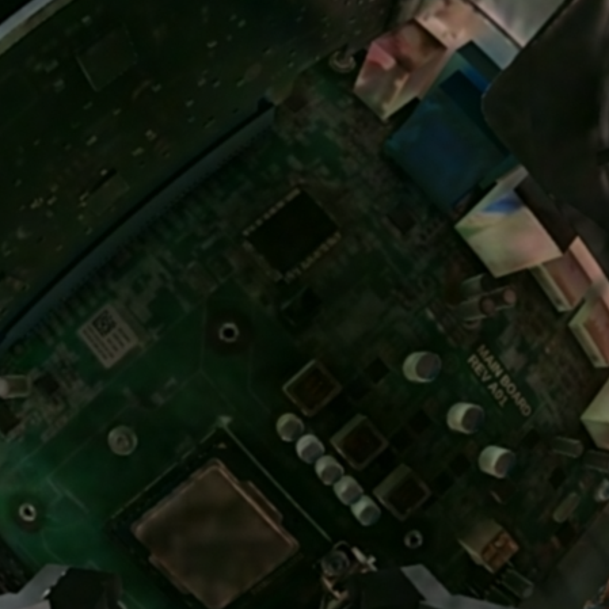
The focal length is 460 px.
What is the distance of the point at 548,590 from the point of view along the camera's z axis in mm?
118

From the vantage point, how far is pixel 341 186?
12.1 cm

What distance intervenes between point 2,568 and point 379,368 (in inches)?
4.64

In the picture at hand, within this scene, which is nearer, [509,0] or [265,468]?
[509,0]

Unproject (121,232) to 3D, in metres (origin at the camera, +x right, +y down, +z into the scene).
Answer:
(-0.044, -0.018, 0.104)

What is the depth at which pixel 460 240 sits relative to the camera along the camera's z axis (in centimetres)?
12.4

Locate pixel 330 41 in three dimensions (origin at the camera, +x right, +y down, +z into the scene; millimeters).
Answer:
(8, -66, 103)

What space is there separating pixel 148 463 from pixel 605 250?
113 millimetres

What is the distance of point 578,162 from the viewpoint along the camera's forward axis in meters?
0.068

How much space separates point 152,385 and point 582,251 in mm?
125

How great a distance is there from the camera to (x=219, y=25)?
0.069 meters

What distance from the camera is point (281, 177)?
12.0 centimetres

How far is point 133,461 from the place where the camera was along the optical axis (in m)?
0.105

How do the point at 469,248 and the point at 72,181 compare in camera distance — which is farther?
the point at 469,248

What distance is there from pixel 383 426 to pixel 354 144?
0.252ft

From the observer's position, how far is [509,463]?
0.109 m

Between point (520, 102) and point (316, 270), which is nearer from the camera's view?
point (520, 102)
